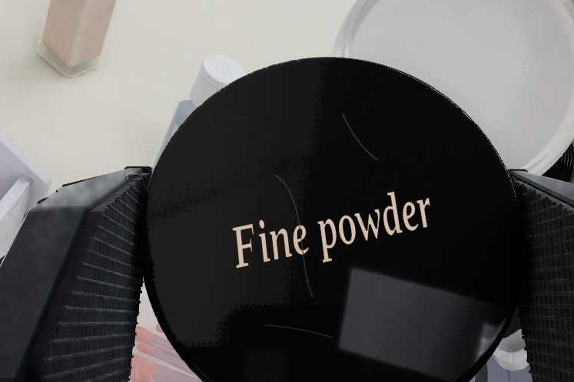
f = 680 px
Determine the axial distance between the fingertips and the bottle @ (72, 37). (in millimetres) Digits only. 315
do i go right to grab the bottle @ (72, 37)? No
